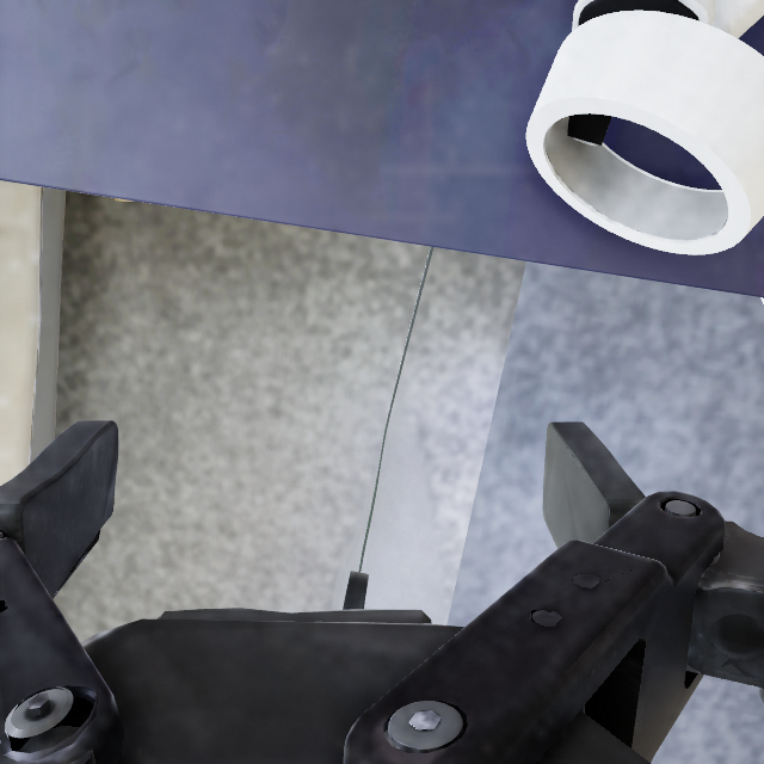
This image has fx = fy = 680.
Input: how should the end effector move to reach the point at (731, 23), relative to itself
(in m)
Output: Right by 0.129 meters, up by 0.105 meters, forward by 0.118 meters.
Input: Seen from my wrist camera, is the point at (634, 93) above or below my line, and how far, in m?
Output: Up by 0.079 meters.
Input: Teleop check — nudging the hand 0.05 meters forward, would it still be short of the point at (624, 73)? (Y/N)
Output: Y.
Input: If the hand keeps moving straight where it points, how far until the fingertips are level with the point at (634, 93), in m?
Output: Around 0.075 meters.
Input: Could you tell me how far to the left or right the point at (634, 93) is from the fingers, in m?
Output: Right by 0.084 meters.
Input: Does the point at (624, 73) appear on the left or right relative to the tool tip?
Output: Right.
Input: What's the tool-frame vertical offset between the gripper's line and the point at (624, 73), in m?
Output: Up by 0.085 meters.
